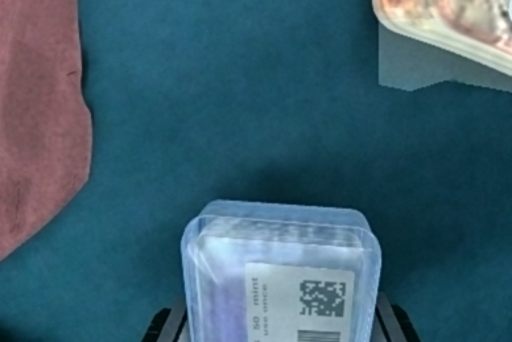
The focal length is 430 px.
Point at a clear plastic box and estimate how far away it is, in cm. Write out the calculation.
Position in the image: (301, 329)
Endpoints: (187, 313), (371, 326)
Span in pixels = sqrt((371 - 187)**2 + (326 - 313)**2) = 184 px
True span ~ 6.0 cm
Depth = focal length * true span / span in pixels = 430 * 6.0 / 184 = 14.0 cm
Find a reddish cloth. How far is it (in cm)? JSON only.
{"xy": [16, 101], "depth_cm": 14.0}
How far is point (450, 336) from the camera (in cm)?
19.7
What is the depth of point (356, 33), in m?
0.147
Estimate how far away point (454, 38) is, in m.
0.114
